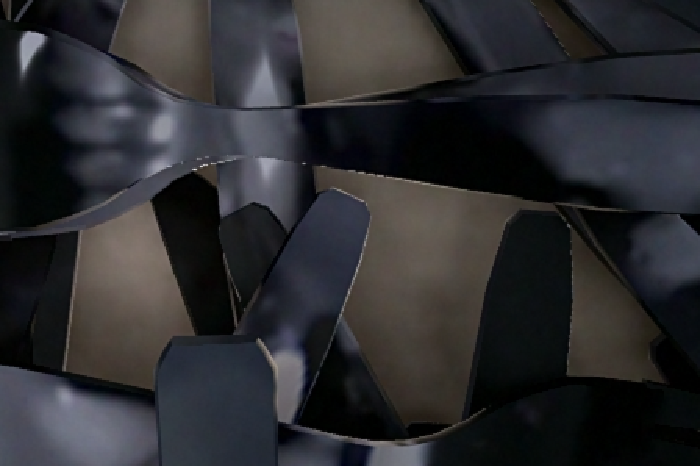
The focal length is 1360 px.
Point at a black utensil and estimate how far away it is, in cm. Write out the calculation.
Position in the image: (528, 332)
Edge pixels: (481, 311), (569, 327)
Size in pixels = √((569 - 481)² + (327 - 311)²) = 89 px
Real size ≈ 1.2 cm
Distance from the camera = focal length × real size / size in pixels = 1360 × 1.2 / 89 = 18.3 cm
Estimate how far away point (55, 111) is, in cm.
16.3
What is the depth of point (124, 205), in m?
0.181
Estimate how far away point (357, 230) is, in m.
0.186
